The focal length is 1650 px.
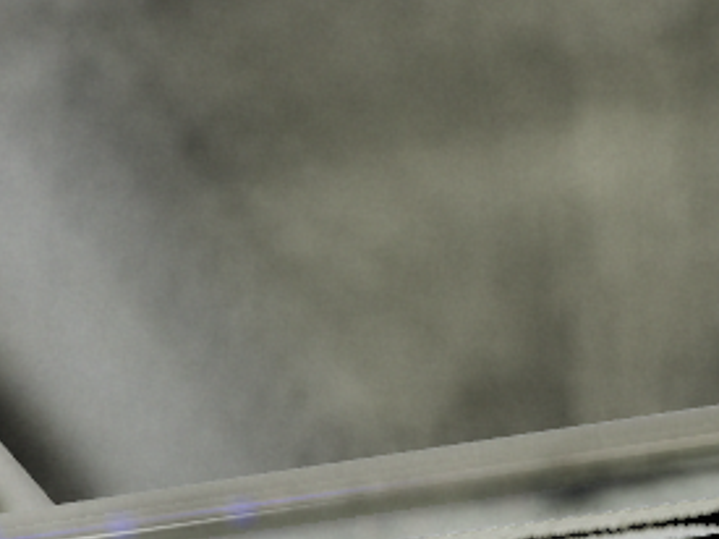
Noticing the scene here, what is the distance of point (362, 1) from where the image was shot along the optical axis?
0.650 feet

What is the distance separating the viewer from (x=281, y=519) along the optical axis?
0.167 metres

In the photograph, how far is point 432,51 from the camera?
0.203m

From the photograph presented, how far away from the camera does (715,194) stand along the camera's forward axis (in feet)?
0.713

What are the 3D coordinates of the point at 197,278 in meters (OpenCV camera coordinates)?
(-0.023, 0.001, 0.239)

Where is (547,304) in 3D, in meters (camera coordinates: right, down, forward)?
(0.027, 0.005, 0.237)

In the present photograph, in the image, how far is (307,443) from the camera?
0.268 meters

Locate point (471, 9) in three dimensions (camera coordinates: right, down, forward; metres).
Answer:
(0.014, -0.031, 0.197)

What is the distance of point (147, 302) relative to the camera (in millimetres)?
244

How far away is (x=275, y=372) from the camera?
0.836 ft

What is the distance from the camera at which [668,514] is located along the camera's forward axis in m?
0.159

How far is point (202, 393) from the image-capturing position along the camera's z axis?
0.260m
